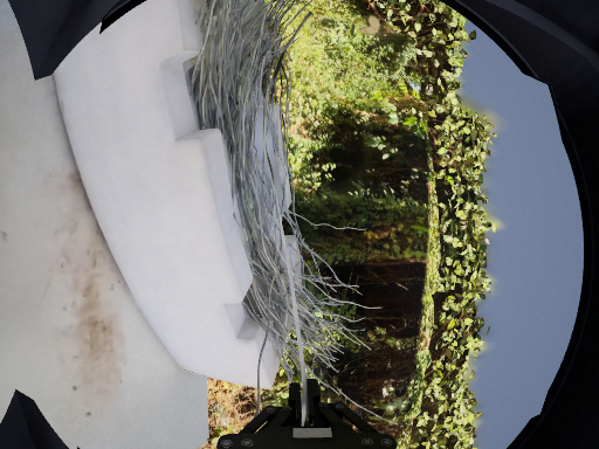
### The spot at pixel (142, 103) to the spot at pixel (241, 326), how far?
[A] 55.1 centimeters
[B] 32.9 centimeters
B

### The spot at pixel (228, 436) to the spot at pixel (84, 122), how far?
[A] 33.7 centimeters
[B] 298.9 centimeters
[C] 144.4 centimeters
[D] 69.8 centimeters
A

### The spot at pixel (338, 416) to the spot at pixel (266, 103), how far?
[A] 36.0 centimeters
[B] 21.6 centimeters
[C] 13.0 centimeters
B

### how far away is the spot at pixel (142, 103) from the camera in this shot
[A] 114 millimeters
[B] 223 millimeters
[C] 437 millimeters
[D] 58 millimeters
B

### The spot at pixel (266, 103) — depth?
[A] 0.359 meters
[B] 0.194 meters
B

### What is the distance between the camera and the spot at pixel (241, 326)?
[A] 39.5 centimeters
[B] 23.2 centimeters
A

